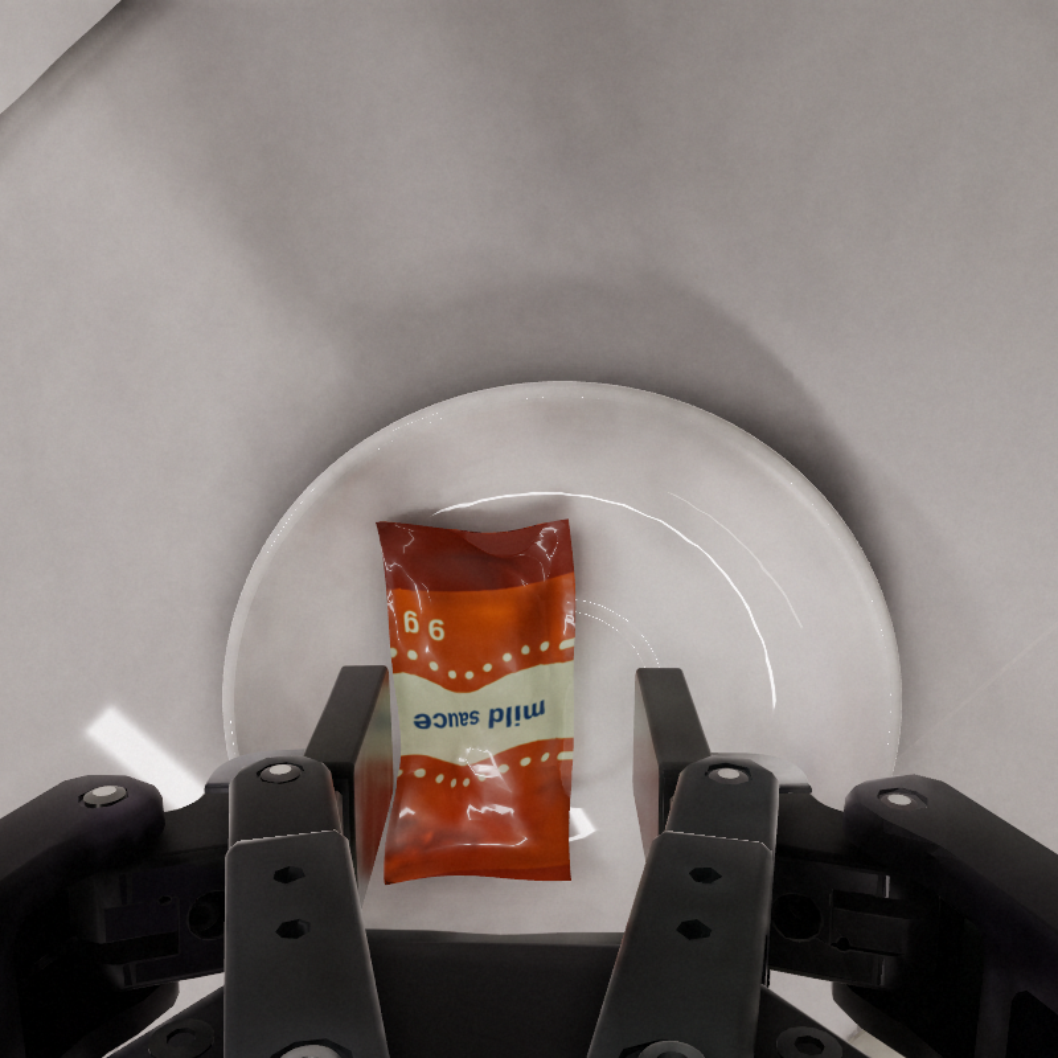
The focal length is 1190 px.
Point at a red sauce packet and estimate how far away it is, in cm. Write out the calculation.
Position in the image: (511, 616)
Edge pixels: (475, 531), (482, 876)
Size in the image = sqrt((482 - 475)^2 + (876 - 531)^2) = 345 px
True size: about 6.7 cm
Distance from the camera = focal length * true size / size in the image = 1190 * 6.7 / 345 = 23.1 cm
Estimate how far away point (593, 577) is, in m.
0.219
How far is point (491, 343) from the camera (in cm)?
21.6
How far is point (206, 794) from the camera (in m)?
0.146
